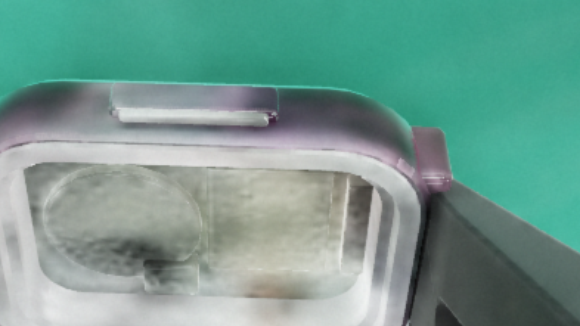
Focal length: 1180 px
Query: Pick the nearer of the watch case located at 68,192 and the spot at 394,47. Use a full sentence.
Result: Looking at the watch case located at 68,192 and the spot at 394,47, what sits nearer the lens is the watch case located at 68,192.
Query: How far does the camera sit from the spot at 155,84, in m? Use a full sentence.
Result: The depth at the spot at 155,84 is 0.11m.
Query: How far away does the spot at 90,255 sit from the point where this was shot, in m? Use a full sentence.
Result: The spot at 90,255 lies at roughly 0.13m from the camera.
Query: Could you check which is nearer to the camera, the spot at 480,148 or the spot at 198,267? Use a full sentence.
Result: Of the spot at 198,267 and the spot at 480,148, the one nearer the lens is the spot at 198,267.
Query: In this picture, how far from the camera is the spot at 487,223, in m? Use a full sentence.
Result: The spot at 487,223 appears at a camera distance of 0.10m.
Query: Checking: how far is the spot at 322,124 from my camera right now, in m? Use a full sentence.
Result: The depth at the spot at 322,124 is 0.11m.
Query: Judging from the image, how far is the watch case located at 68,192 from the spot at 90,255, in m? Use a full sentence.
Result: distance from the watch case located at 68,192 to the spot at 90,255 is roughly 0.01m
